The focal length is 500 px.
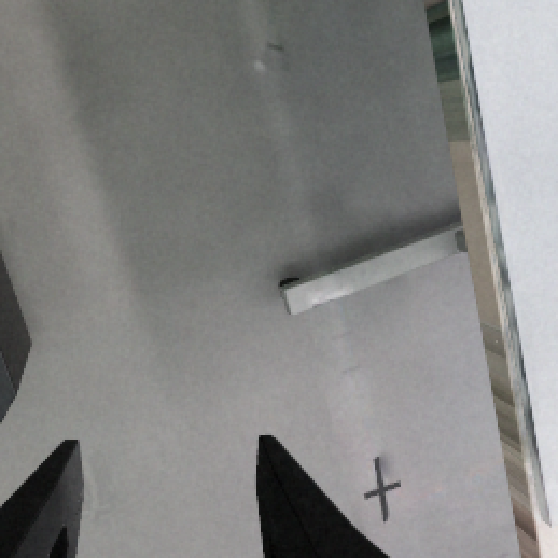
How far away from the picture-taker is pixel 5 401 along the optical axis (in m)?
0.686

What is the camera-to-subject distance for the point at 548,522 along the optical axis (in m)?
0.503

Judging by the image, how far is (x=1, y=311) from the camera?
718mm

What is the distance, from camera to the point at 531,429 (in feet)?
1.553

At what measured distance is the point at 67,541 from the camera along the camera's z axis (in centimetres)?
8.8

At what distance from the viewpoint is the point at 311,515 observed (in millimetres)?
76

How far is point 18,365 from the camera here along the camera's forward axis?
29.09 inches
